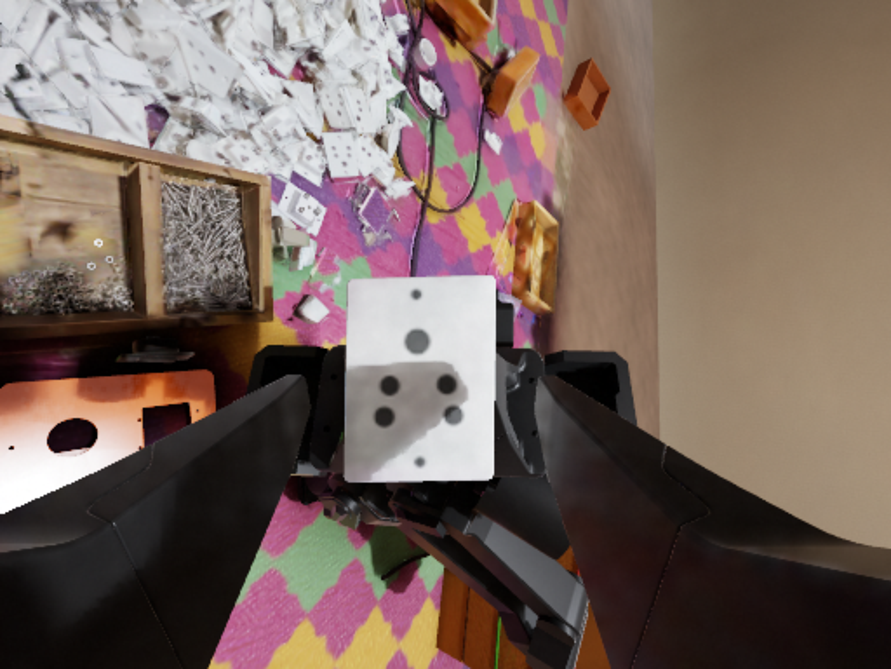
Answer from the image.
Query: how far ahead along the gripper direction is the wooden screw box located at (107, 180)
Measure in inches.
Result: 10.9 in
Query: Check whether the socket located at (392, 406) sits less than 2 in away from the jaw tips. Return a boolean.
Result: true
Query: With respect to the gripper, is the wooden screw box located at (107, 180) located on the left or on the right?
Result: left
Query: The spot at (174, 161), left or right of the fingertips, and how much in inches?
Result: left by 8.8 in
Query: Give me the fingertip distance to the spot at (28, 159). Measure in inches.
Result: 15.7 in
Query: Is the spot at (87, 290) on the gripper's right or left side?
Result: left
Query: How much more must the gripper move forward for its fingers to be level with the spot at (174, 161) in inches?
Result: 11.2 in
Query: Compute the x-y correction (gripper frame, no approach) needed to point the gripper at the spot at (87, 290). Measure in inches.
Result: left by 11.8 in, then down by 2.1 in
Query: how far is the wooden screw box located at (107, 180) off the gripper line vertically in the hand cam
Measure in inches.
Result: up by 1.3 in
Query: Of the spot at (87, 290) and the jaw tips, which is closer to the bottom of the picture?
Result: the jaw tips
